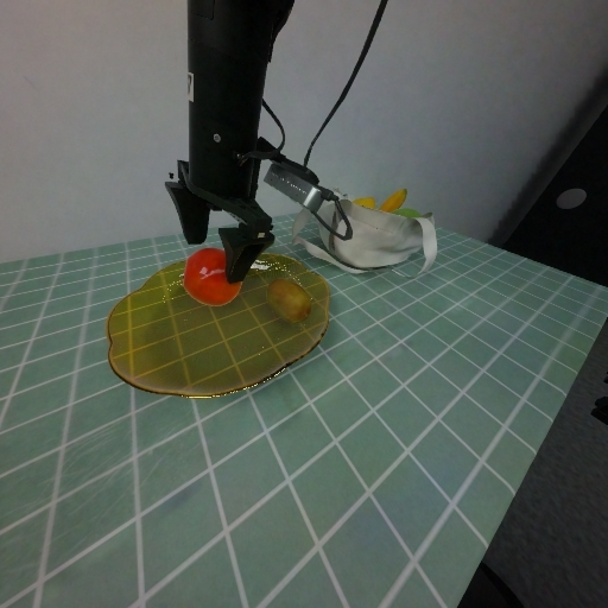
How far does the red fruit at (x=210, y=266) lie from the point of view of this shot, in cm?

24

distance camera the brown kiwi fruit at (x=286, y=295)
Measure in cm.

24

Which object has the greater depth, the point at (x=312, y=597) or the point at (x=62, y=366)?

point at (x=62, y=366)

